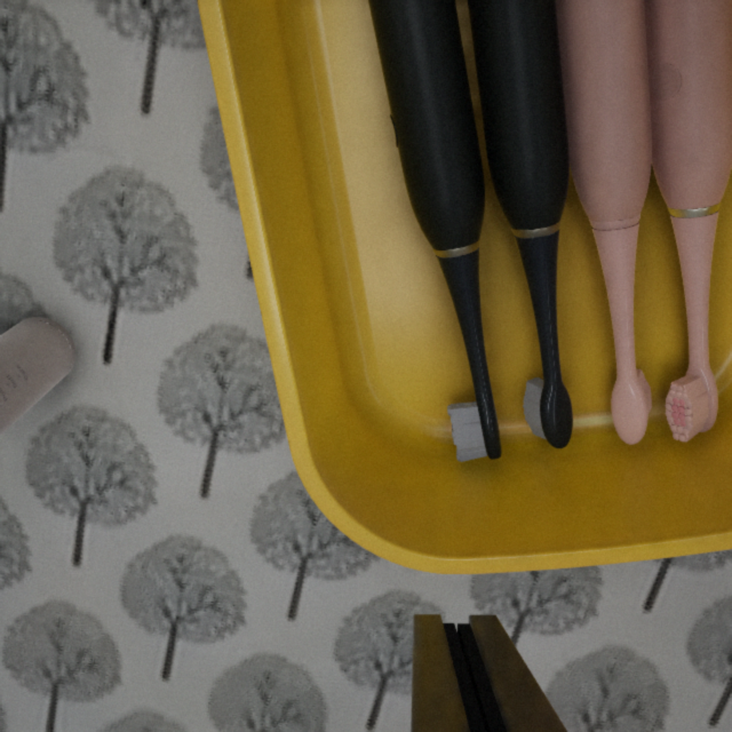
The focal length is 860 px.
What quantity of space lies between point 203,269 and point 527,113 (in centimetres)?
12.0

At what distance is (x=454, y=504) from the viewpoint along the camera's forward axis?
275mm

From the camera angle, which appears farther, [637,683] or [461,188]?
[637,683]

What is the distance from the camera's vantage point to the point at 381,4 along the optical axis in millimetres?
239

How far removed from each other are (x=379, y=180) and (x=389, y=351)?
59 mm

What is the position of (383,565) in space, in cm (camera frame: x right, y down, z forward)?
(0.7, 7.7, 33.0)

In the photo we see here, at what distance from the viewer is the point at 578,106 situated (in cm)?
24.5

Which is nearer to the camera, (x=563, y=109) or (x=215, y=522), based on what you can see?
(x=563, y=109)

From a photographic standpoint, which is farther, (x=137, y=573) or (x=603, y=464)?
(x=137, y=573)

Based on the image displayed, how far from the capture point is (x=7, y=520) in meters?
0.33

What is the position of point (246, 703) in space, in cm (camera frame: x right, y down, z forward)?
(-5.0, 14.1, 35.8)

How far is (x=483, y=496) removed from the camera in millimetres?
278

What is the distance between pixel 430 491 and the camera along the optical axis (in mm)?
282

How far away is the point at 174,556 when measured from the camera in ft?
1.10

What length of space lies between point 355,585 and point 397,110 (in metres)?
0.18

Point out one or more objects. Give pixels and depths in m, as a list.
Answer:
- black toothbrush [524, 126]: 0.244 m
- pink toothbrush [609, 97]: 0.239 m

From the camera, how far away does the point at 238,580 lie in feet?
1.11

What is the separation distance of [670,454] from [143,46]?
21.4 cm
